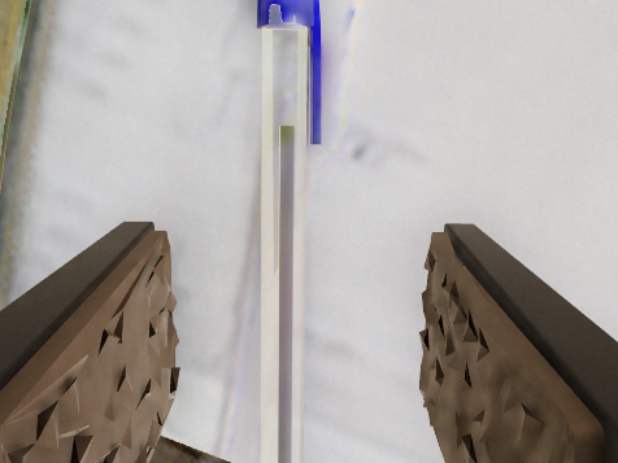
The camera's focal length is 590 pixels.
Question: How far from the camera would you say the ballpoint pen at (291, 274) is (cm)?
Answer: It's roughly 10.5 cm from the lens.

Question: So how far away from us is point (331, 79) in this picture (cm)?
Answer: Roughly 10.9 cm.

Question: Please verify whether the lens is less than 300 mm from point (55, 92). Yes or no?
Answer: Yes.

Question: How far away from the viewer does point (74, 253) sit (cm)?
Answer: I'd say 11.1 cm.

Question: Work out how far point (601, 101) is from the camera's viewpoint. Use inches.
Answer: About 4.3 in from the camera.

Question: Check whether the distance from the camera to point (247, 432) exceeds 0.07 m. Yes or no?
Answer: Yes.

